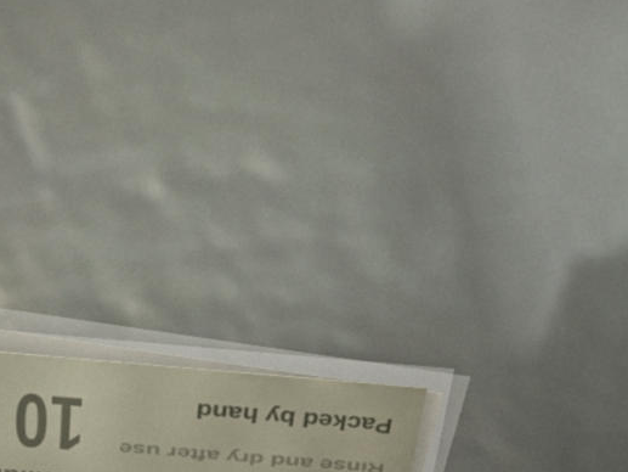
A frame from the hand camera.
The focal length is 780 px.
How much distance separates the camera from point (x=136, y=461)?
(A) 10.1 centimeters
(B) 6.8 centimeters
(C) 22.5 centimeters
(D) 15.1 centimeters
(A)

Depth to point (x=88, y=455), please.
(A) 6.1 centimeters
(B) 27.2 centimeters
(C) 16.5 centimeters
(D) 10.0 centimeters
(D)

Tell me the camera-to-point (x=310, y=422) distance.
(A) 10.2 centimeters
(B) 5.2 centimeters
(A)

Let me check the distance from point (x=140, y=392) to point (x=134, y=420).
0.4 centimeters

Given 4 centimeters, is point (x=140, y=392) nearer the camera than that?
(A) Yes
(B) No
(B)

